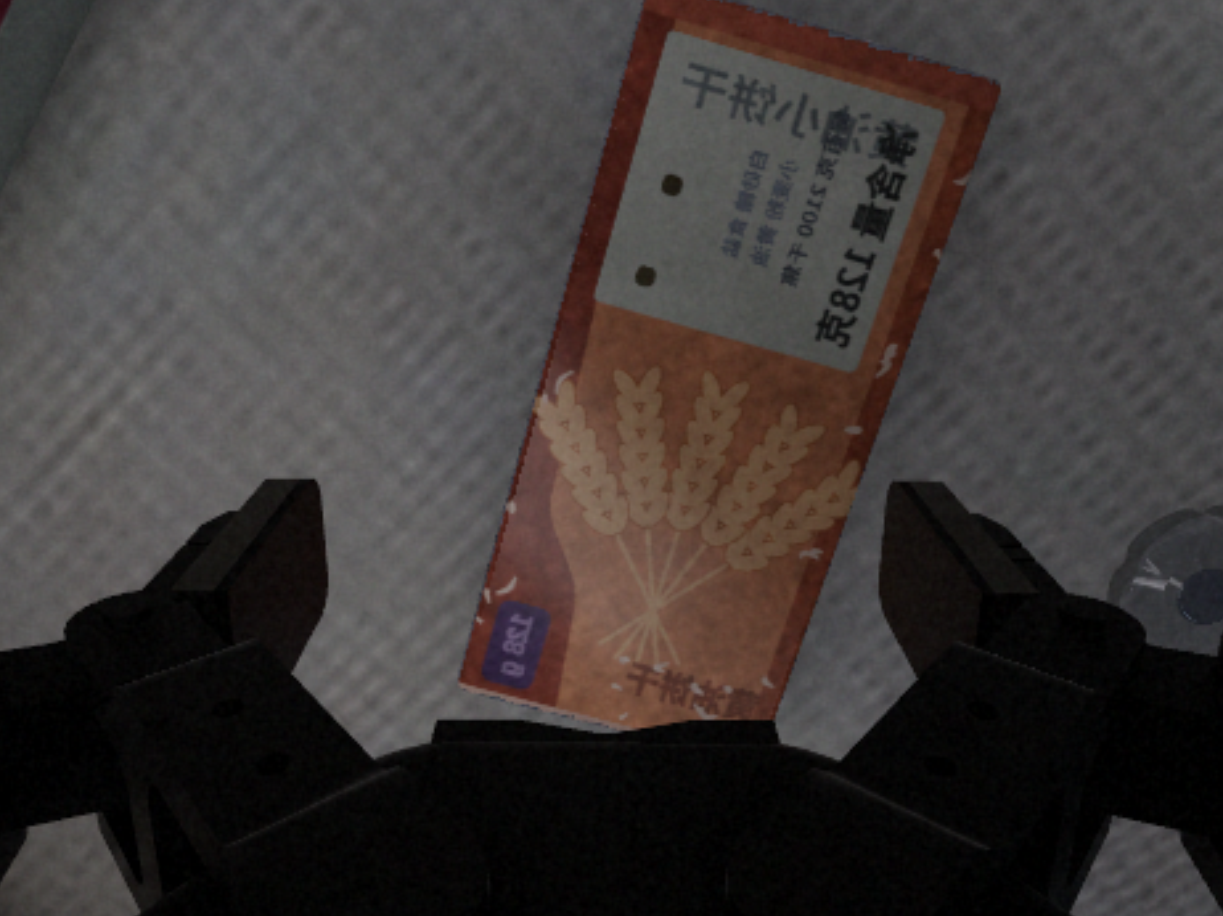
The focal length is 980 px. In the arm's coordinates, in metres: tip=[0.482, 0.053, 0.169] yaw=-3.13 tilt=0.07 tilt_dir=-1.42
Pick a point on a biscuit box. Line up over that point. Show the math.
Biscuit box: pixel (665, 409)
Going straight down, the gripper lands at: (606, 376)
Error right in the picture ≈ 0.016 m
Error up in the picture ≈ -0.008 m
Picture right, in the arm's axes = (cos(yaw), sin(yaw)) = (cos(-3.13), sin(-3.13)) = (-1.000, -0.012)
Picture up, in the arm's axes = (-sin(yaw), cos(yaw)) = (0.012, -1.000)
Move = error right × picture right + error up × picture up = 0.016 × (-1.000, -0.012) + (-0.008) × (0.012, -1.000) = (-0.016, 0.008) m
Target = tip + move = (0.482, 0.053) + (-0.016, 0.008) = (0.466, 0.061) m
Length of the move = √((-0.016)² + 0.008²) = 0.018 m
Lined up before the move (within 0.02 m)? 0.018 < 0.02, so yes
